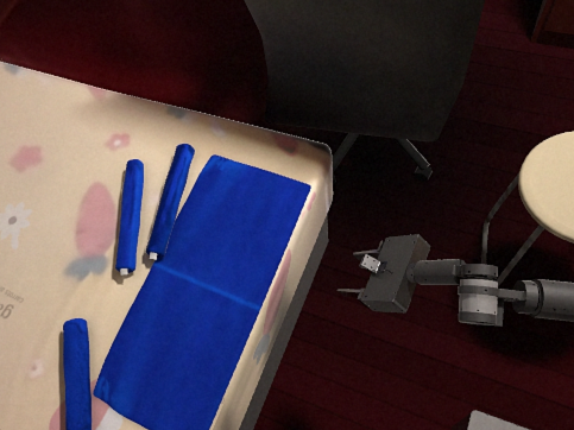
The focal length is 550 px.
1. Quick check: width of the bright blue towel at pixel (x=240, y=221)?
29 centimetres, roughly.
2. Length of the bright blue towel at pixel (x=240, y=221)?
close to 69 centimetres
